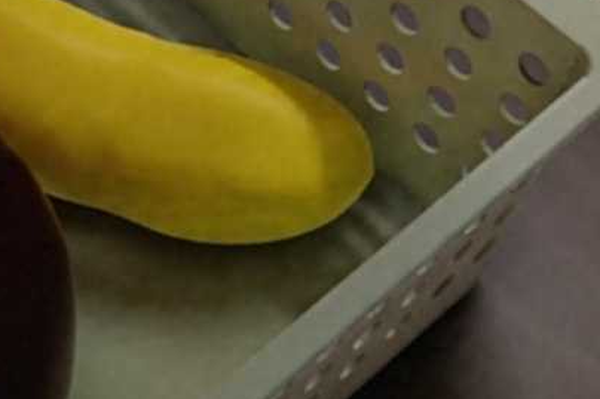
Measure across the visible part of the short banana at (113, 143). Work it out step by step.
Physical size ~ 4.2 cm
Edges: (92, 207), (149, 35)
Apparent size = sqrt((149 - 92)**2 + (207 - 35)**2) = 181 px
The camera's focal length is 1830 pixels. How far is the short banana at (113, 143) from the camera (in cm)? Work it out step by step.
Depth = focal length * physical size / apparent size = 1830 * 4.2 / 181 = 42.5 cm
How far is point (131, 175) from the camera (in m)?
0.408
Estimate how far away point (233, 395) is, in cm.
32.4
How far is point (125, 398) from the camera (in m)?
0.411
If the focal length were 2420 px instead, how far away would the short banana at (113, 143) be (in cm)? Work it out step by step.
Depth = focal length * physical size / apparent size = 2420 * 4.2 / 181 = 56.2 cm
